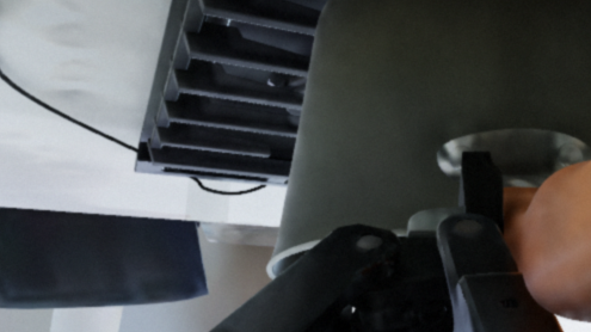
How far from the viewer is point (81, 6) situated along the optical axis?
17.49 inches

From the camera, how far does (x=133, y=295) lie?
1147 millimetres

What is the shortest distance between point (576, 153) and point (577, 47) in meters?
0.044

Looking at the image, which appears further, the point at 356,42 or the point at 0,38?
the point at 0,38

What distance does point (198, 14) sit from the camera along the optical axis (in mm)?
408

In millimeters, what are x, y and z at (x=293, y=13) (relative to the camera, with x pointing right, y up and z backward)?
(-1, 85, -385)

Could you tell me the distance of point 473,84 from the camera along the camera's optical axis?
0.228m

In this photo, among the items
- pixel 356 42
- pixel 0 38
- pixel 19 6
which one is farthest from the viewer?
pixel 0 38

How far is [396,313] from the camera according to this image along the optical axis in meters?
0.124

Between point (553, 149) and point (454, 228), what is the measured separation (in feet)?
0.349

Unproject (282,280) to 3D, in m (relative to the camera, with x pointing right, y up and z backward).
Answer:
(-0.002, -0.018, -0.113)

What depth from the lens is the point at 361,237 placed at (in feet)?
0.408

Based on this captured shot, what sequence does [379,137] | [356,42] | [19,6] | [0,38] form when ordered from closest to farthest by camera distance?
[379,137], [356,42], [19,6], [0,38]

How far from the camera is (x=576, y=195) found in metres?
0.057

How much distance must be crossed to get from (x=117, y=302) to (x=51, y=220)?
0.163 m

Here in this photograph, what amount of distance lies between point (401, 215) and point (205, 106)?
0.343 meters

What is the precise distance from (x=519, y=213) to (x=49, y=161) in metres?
0.708

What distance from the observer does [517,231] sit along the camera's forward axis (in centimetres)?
11.5

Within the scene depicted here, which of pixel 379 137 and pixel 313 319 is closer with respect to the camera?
pixel 313 319

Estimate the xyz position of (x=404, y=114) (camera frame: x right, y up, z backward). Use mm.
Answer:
(38, 18, -236)

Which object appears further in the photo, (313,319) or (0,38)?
(0,38)

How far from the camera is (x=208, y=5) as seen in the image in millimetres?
373

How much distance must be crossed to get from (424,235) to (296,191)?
141 mm
